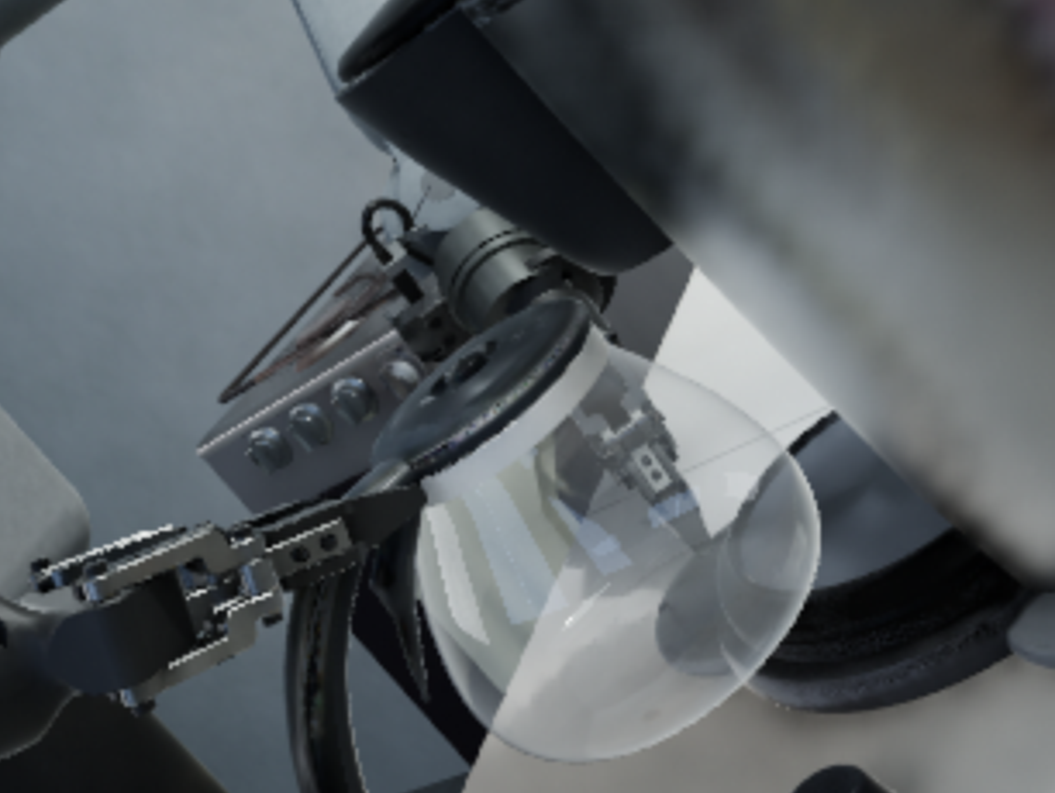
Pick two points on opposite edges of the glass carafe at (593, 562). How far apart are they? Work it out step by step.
Real size ≈ 15.3 cm
Edges: (386, 422), (754, 671)
Apparent size = √((754 − 386)² + (671 − 422)²) = 444 px
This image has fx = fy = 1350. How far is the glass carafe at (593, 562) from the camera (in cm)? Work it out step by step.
Depth = focal length × real size ÷ apparent size = 1350 × 15.3 ÷ 444 = 46.5 cm
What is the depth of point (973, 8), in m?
0.376
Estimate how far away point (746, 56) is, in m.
0.362
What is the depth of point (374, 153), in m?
1.869
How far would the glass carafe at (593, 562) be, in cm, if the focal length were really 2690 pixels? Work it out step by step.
Depth = focal length × real size ÷ apparent size = 2690 × 15.3 ÷ 444 = 92.7 cm
